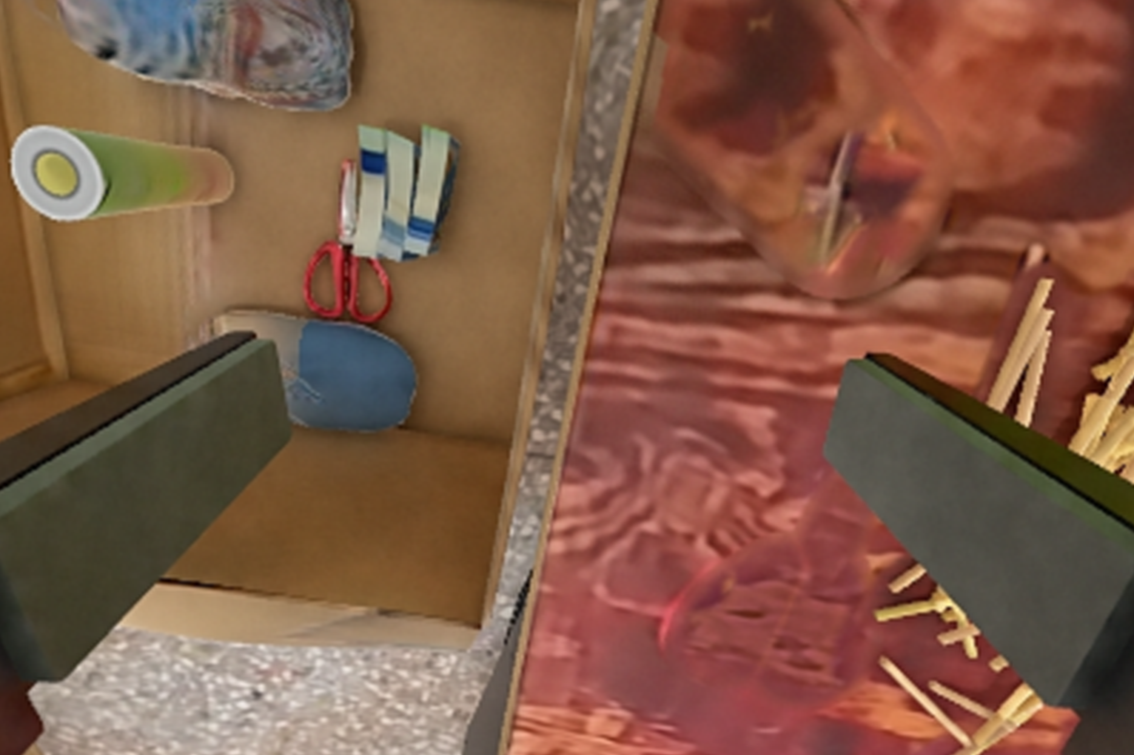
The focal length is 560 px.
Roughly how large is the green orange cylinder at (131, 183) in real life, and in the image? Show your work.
Actual size ≈ 17.7 cm
Opposite edges: (11, 166), (227, 198)
Apparent size = √((227 − 11)² + (198 − 166)²) = 218 px
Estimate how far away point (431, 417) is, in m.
0.616
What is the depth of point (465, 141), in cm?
52.8
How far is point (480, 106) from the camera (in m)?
0.519
